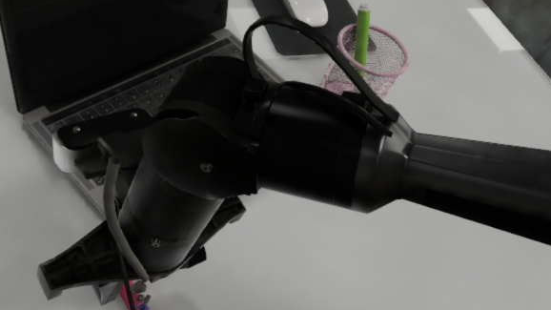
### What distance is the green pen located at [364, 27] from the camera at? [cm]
68.4 centimetres

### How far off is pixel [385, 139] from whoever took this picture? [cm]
27.5 centimetres

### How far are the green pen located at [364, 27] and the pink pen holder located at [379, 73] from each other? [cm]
6.9 centimetres

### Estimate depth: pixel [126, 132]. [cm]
41.7 centimetres

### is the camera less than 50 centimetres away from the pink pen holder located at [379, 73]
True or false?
false

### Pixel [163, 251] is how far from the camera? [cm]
38.2 centimetres

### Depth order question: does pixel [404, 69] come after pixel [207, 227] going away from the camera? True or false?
true

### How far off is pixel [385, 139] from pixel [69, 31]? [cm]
41.3 centimetres

